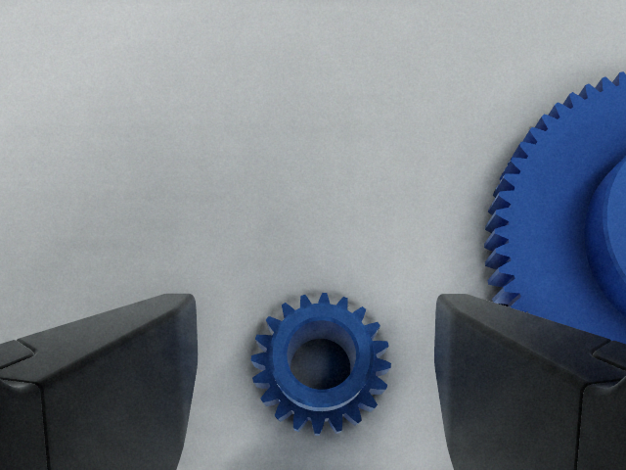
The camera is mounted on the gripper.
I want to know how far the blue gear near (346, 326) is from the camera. 13.1 cm
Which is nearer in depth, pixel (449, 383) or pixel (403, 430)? pixel (449, 383)
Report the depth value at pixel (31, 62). 16.4 cm
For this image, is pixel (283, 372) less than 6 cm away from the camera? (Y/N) N
